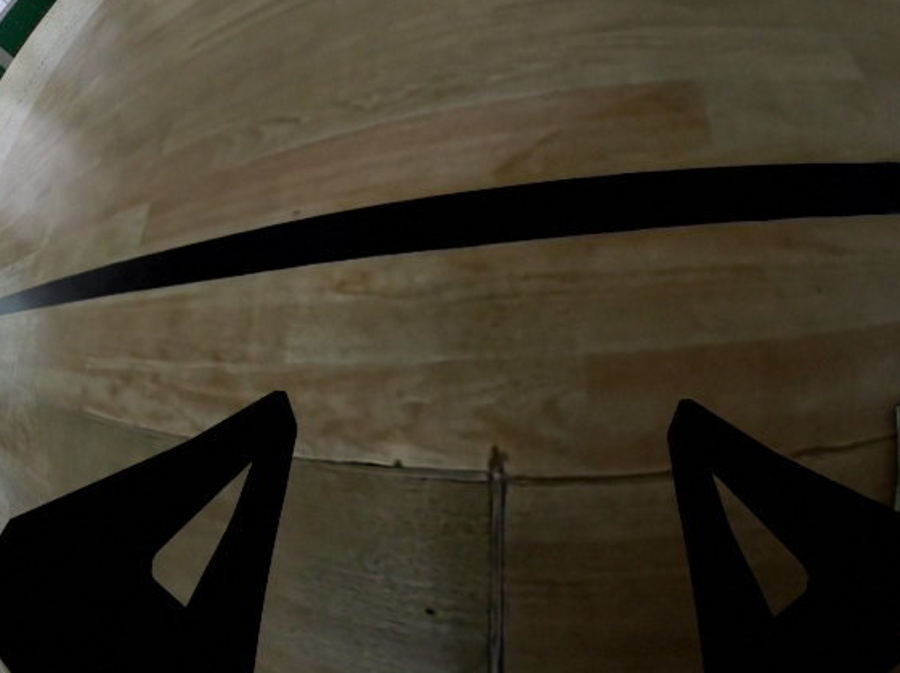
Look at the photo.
How should I move, left or right, to get my gripper in line with the surface at 510,572? Use a full sentence. -> To bring the tool in line with the surface at 510,572, nudge it right.
How much up-down offset separates the surface at 510,572 from the TCP's approach line in the tool frame? Use a full sentence. -> In the gripper frame, the vertical correction needed to align with the surface at 510,572 is 148 mm down.
Relative to the gripper, how far over to the left or right is the surface at 746,327? Use a full sentence. -> The lateral move that lines the hand up with the surface at 746,327 is 137 mm right.
